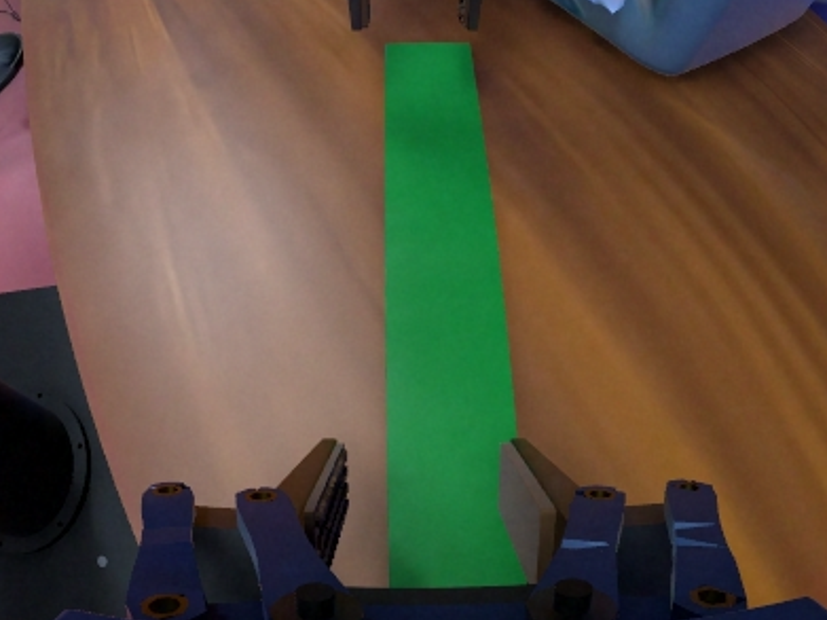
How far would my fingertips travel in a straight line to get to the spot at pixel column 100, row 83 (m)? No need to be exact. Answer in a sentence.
The gap from the gripper tips to the spot at pixel column 100, row 83 is around 0.32 m.
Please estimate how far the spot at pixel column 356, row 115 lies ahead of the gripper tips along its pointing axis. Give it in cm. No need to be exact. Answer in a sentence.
The axial distance from the jaws to the spot at pixel column 356, row 115 is 14 cm.
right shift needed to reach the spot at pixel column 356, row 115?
no
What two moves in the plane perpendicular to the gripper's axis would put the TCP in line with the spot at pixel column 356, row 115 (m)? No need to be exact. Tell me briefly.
It's 0.03 m left and 0.15 m up.
